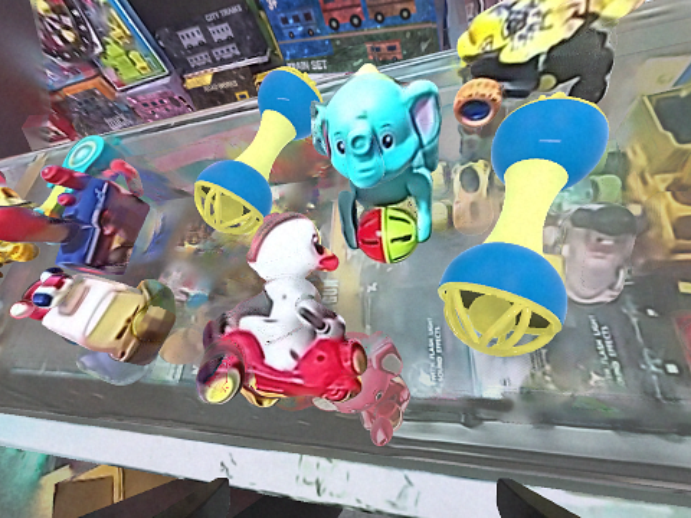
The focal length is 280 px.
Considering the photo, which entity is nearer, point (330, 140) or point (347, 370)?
point (330, 140)

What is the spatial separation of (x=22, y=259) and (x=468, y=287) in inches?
18.12

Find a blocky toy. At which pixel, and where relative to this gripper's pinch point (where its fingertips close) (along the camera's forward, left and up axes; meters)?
(134,320), offset (0.129, 0.169, 0.027)

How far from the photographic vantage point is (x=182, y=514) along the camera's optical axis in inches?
2.79

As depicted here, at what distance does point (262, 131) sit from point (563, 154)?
22.6 centimetres

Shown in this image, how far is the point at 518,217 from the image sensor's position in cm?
15.8

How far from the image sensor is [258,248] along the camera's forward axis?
0.191 metres

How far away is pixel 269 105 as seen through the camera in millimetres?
251

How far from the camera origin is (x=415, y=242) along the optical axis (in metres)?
0.186

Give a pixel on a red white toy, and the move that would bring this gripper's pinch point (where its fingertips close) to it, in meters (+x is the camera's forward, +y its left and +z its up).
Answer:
(292, 331), offset (0.085, 0.039, 0.029)

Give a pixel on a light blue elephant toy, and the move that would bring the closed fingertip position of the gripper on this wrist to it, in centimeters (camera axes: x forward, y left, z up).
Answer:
(382, 138), offset (3.8, -1.1, 13.0)

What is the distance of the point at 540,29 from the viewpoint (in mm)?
182

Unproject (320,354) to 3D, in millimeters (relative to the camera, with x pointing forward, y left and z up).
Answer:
(161, 14, -55)

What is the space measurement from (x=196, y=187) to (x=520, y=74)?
0.881ft

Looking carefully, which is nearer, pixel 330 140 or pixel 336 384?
pixel 330 140

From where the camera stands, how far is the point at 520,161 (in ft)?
0.558

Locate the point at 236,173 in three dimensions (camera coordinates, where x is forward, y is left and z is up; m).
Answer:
(0.221, 0.085, 0.067)

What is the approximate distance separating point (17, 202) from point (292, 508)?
551 millimetres

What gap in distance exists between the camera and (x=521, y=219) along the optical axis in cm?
15.7

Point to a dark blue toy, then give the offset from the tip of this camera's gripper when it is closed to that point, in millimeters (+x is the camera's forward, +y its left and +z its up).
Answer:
[98,206], offset (181, 241, 124)
